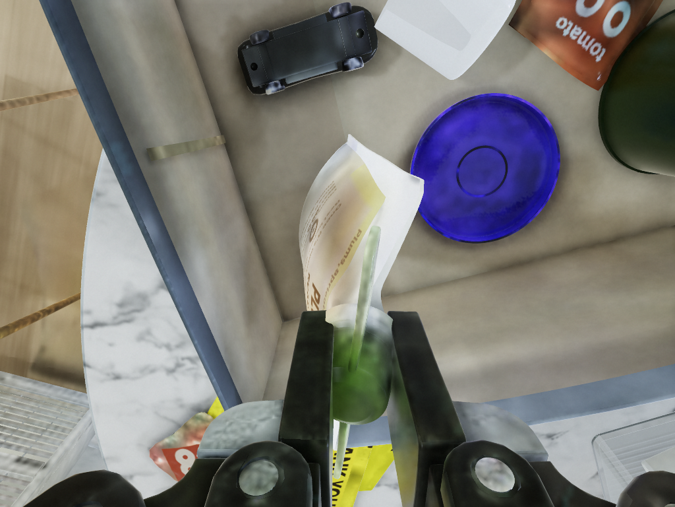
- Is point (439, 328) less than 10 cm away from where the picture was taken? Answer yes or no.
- No
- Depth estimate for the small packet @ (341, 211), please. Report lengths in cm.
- 11.2 cm
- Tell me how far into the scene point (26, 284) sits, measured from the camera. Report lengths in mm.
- 1063 mm
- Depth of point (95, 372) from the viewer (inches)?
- 11.5 in
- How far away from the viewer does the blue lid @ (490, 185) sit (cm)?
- 23.7 cm
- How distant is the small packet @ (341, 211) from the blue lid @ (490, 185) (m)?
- 0.157 m
